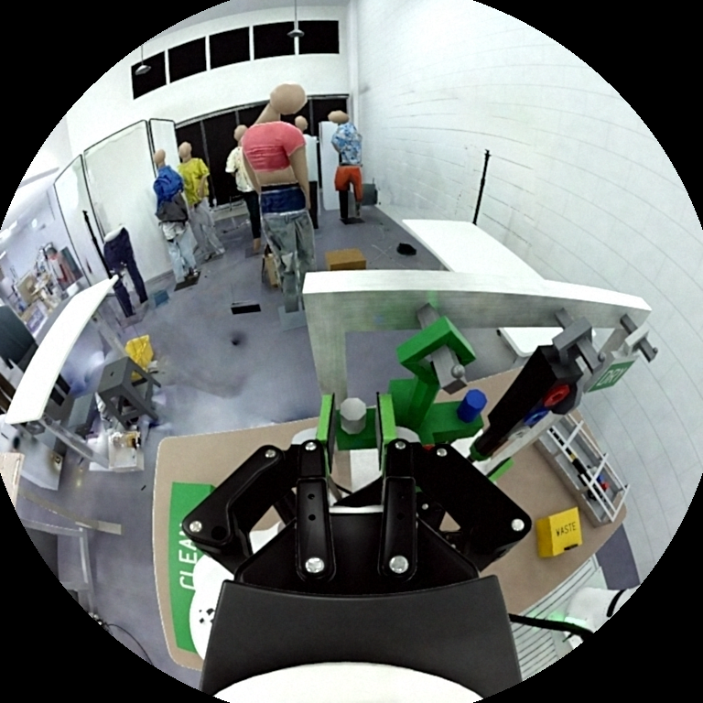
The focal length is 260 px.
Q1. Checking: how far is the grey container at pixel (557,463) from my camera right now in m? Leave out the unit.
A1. 0.438

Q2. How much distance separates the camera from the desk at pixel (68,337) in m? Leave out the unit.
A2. 0.864

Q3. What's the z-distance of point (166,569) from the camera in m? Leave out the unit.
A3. 0.306

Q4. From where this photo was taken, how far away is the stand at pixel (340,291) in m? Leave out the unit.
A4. 0.123

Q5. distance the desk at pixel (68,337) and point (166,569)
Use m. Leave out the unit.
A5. 1.538

